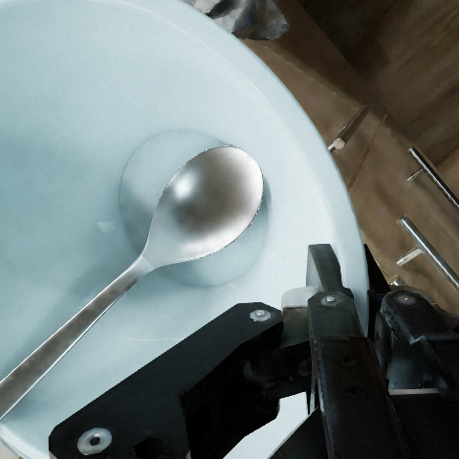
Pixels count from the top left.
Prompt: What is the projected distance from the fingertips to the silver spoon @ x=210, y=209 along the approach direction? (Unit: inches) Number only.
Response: 2.4

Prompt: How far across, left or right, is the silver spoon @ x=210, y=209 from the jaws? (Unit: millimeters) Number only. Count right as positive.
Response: -45

